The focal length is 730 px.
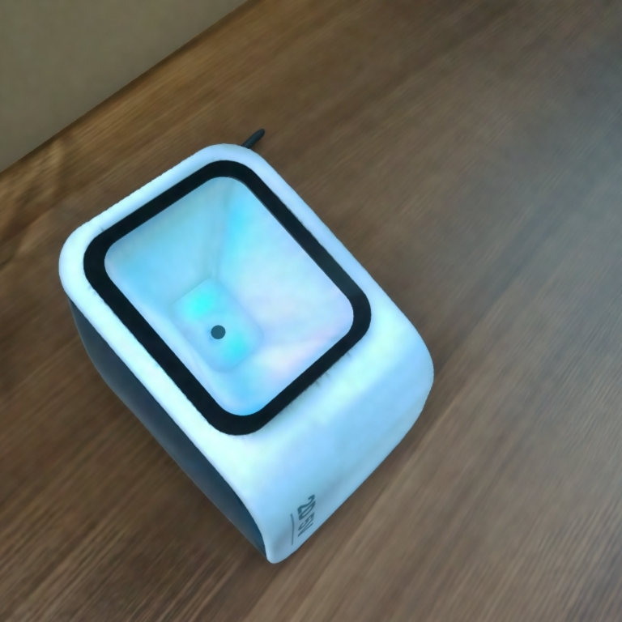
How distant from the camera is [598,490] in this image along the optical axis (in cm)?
29.5

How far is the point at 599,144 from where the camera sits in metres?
0.41

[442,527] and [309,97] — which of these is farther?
[309,97]

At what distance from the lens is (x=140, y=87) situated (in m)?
0.41

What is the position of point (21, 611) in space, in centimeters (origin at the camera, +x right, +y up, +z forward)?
(-10.2, -10.6, 25.7)

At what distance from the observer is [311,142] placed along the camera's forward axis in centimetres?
39.8

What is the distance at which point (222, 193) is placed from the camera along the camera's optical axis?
26.6 centimetres

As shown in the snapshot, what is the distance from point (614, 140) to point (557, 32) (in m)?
0.10

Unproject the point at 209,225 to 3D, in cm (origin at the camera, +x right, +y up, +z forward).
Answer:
(-3.8, 3.2, 27.1)

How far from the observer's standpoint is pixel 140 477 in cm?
28.6

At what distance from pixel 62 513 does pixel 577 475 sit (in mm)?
204

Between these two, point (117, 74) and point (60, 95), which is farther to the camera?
point (117, 74)

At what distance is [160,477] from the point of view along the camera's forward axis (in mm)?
287

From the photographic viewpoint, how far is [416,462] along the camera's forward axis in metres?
0.30

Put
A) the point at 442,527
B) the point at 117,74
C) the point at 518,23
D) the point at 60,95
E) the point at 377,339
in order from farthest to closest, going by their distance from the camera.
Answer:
1. the point at 518,23
2. the point at 117,74
3. the point at 60,95
4. the point at 442,527
5. the point at 377,339

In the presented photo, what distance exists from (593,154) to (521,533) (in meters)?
0.23

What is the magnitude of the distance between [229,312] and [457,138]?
7.64 inches

